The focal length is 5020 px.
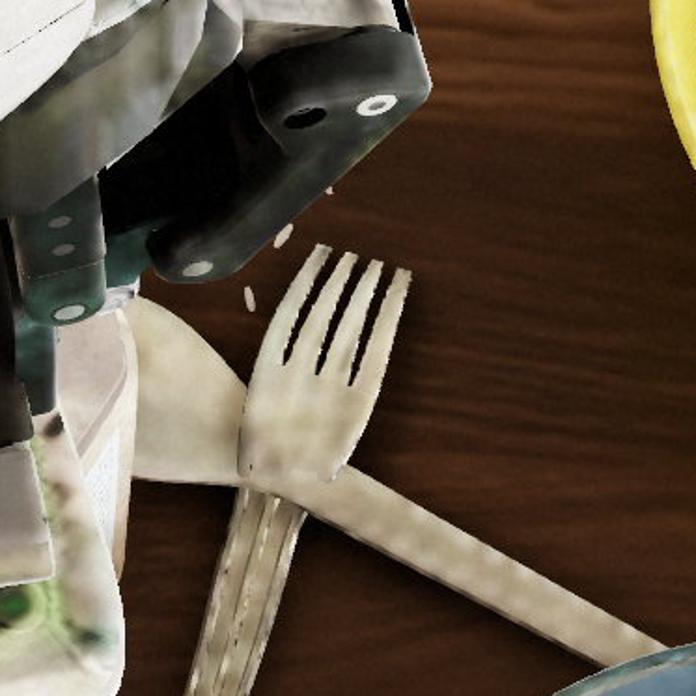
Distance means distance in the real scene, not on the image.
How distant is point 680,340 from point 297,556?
9.2 centimetres

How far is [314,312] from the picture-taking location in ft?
3.314

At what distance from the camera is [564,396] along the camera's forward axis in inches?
40.11

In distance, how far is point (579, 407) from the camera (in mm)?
1018

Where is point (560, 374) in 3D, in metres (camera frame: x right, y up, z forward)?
(0.043, -0.005, 1.021)

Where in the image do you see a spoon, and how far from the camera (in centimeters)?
(174, 366), 101.1 centimeters

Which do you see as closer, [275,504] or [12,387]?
[12,387]

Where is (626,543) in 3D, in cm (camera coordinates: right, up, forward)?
(5.6, -3.9, 100.8)

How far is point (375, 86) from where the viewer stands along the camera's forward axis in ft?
2.190

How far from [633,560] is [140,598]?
0.099 metres

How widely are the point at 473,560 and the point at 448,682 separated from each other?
0.080 ft

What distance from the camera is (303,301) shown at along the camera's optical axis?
1012 mm

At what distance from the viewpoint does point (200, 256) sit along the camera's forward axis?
2.304 ft

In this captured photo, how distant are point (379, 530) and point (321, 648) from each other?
26 millimetres

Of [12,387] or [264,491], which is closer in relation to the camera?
[12,387]

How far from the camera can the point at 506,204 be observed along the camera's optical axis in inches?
40.70

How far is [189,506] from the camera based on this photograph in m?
1.004
